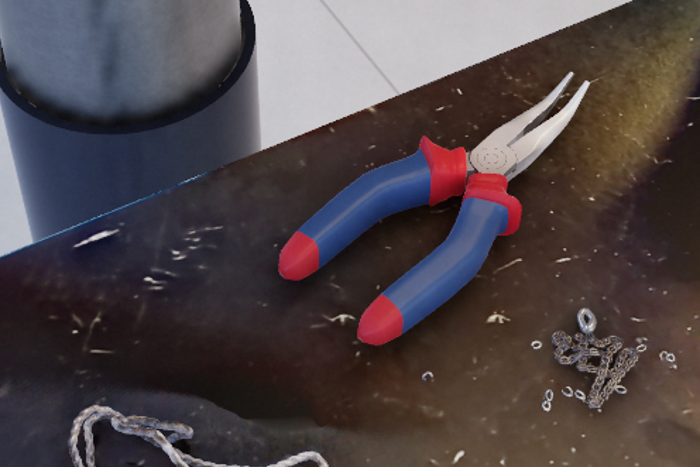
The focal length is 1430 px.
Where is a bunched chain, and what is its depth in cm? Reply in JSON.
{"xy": [566, 340], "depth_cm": 54.5}
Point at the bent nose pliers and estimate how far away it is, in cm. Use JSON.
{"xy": [411, 291], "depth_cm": 53.9}
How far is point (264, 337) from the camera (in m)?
0.558
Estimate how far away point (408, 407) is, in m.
0.532
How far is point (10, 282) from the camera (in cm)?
58.6
